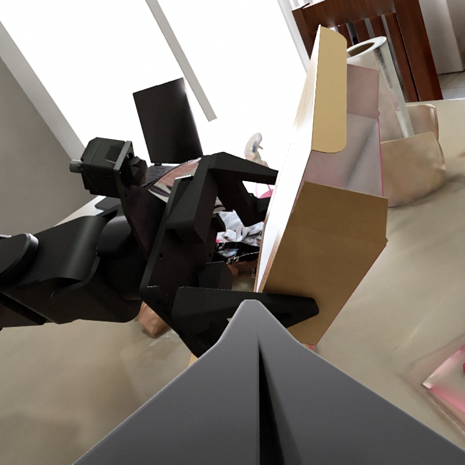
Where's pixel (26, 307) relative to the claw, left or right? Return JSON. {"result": "left"}
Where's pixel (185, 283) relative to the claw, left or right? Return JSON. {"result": "left"}
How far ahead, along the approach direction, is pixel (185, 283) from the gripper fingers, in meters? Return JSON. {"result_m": 0.171}
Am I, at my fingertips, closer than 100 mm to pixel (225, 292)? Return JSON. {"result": false}
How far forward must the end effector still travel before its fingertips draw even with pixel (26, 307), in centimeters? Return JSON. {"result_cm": 23.0}
